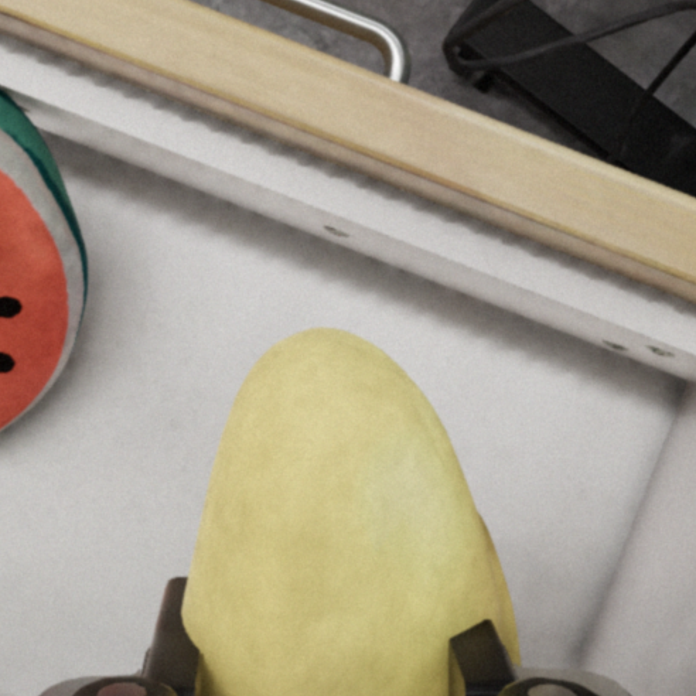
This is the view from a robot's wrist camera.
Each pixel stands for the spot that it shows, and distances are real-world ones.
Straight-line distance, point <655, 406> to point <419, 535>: 27.2 cm.
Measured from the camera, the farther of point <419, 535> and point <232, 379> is point <232, 379>.
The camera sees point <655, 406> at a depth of 39.0 cm.
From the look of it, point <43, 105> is 29.0 cm from the camera.
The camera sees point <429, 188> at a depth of 27.2 cm.
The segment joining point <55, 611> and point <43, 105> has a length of 18.0 cm.
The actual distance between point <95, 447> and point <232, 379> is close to 5.3 cm.
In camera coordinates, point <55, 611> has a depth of 38.0 cm.
